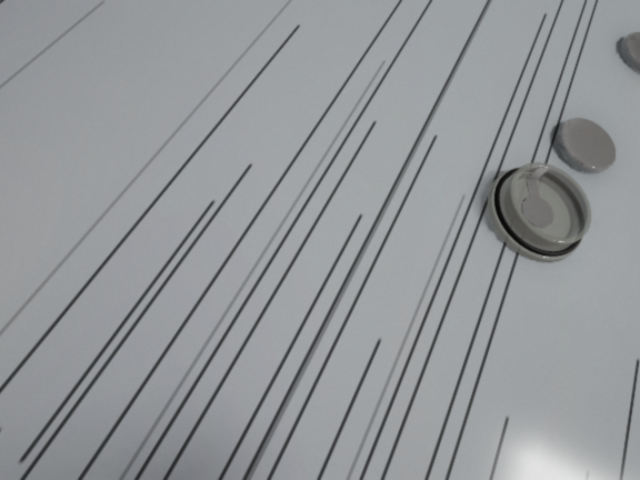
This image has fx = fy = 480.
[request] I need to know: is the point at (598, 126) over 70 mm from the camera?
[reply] Yes.
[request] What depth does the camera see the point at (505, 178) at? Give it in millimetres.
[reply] 132 mm.
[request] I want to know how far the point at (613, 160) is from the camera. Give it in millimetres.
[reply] 143 mm.
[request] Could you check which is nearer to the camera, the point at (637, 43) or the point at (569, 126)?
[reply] The point at (569, 126).
